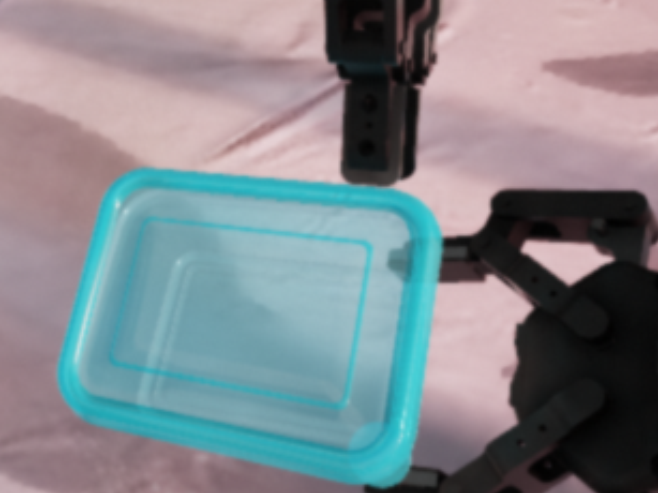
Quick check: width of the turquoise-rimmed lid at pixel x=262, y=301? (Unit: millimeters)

142 mm

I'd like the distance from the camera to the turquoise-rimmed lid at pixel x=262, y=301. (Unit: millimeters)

315 mm

